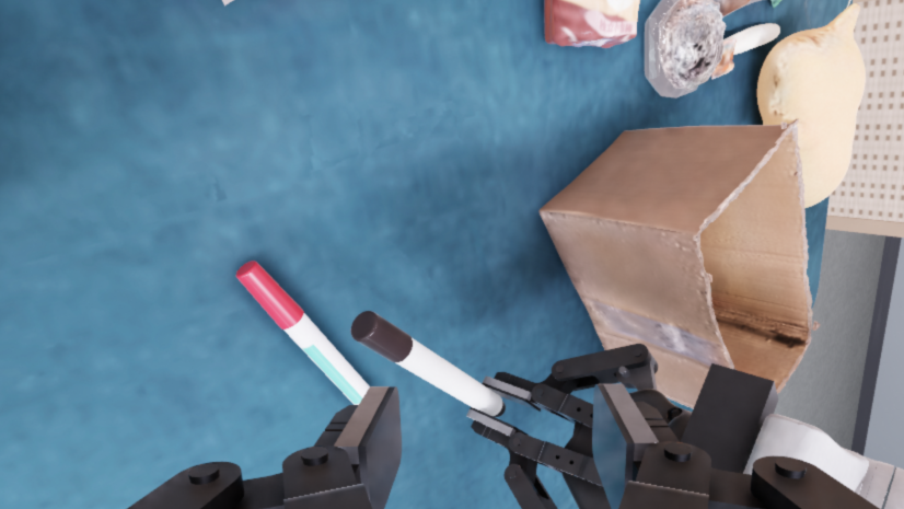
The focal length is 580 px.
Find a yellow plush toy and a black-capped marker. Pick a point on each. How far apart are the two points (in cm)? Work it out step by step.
Yellow plush toy: at (800, 69), depth ≈ 59.6 cm
Black-capped marker: at (436, 374), depth ≈ 32.6 cm
Difference in the image plane ≈ 45.4 cm
Depth difference = 59.6 - 32.6 = 27.0 cm
Total distance = √(difference in the image plane² + depth difference²) = √(45.4² + 27.0²) = 52.8 cm
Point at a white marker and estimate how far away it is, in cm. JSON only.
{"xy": [329, 356], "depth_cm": 38.2}
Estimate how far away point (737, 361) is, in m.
0.584
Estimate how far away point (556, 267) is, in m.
0.530
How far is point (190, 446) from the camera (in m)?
0.354
